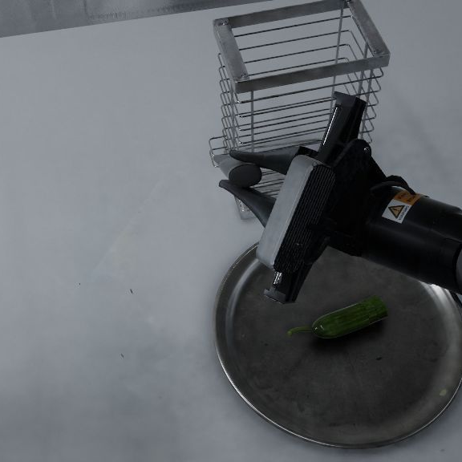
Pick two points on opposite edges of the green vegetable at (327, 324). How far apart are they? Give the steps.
Real size: about 2.4 cm
Opposite edges: (324, 315), (332, 337)
Size in pixels = sqrt((332 - 324)^2 + (337 - 315)^2) = 23 px
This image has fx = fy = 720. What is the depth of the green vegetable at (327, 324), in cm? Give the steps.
Depth = focal length * real size / size in pixels = 720 * 2.4 / 23 = 75.1 cm
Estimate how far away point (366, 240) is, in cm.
50.3
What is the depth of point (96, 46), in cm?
101.6
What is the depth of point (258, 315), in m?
0.760
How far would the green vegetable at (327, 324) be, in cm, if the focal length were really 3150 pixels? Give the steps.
Depth = focal length * real size / size in pixels = 3150 * 2.4 / 23 = 328.7 cm
